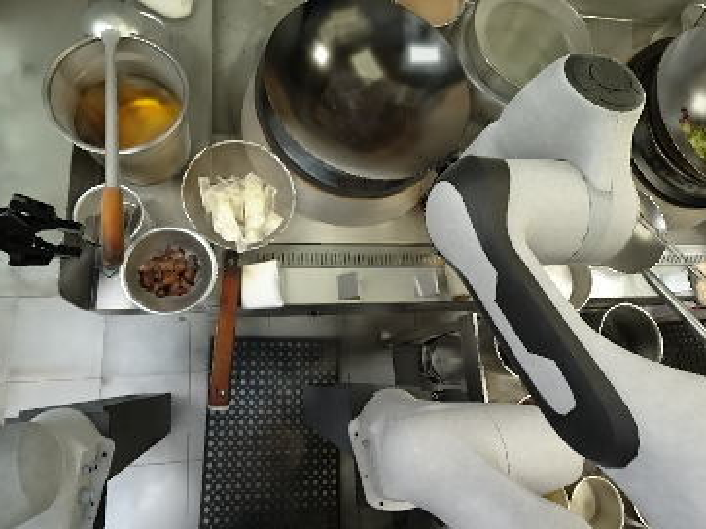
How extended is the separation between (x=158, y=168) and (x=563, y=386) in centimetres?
79.7

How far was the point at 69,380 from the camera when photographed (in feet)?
4.72

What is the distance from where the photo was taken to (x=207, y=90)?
3.234 feet

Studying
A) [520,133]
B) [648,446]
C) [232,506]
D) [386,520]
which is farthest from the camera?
[386,520]

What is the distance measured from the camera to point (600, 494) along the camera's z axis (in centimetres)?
96.1

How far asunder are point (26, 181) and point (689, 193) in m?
2.18

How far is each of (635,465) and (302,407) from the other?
4.801 feet

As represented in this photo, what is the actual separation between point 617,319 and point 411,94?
73.9 cm

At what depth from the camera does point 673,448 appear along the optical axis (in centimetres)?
25.3

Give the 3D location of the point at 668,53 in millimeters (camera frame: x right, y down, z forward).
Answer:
(790, -534, 1148)

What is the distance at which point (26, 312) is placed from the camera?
1.46m

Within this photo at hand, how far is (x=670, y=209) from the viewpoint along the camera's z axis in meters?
1.22

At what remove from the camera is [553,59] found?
3.892 feet

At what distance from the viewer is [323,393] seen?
121.7 centimetres

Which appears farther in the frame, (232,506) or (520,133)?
(232,506)

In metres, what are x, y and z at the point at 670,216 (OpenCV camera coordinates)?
(0.859, -0.130, 1.240)
